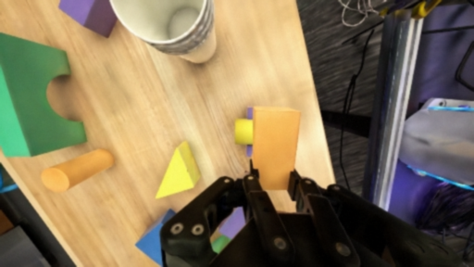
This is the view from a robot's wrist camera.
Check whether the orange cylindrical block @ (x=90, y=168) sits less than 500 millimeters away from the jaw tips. Yes.
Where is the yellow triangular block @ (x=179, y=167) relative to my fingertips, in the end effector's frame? Left by 131 millimeters; down by 35 millimeters; forward by 62 millimeters.
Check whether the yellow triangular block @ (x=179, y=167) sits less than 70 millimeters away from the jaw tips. No.
